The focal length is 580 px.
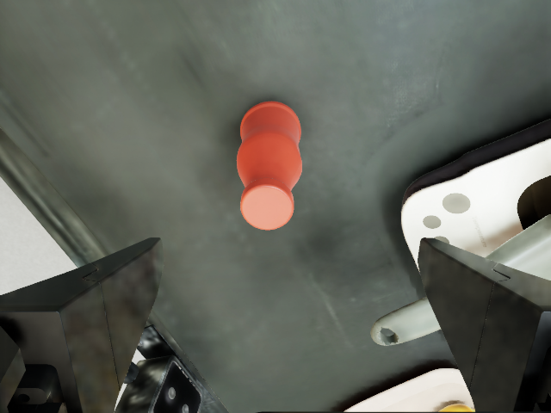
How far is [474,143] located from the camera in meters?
0.29

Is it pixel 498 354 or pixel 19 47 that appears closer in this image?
pixel 498 354

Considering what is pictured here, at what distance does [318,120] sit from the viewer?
28.7 centimetres

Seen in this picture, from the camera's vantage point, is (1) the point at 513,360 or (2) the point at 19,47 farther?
(2) the point at 19,47

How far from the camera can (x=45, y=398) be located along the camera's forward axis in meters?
0.12

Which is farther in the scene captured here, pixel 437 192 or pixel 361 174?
pixel 361 174

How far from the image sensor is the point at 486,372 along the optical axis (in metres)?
0.15

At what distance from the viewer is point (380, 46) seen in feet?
0.87

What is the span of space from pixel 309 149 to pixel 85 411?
18.6 cm

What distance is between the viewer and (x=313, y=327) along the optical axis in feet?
1.19

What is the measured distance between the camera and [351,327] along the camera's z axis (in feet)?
1.19

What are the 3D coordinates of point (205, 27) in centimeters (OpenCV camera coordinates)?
(-3.2, -8.1, 26.1)

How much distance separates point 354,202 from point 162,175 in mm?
103

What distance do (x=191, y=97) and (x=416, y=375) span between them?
0.24 meters

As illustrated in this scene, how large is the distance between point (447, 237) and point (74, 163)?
0.19 meters

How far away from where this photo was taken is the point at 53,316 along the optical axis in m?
0.12

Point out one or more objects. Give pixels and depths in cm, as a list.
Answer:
- red container (262, 198): 22.3 cm

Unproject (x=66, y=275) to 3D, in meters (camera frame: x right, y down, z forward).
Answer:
(-0.053, 0.018, 0.147)
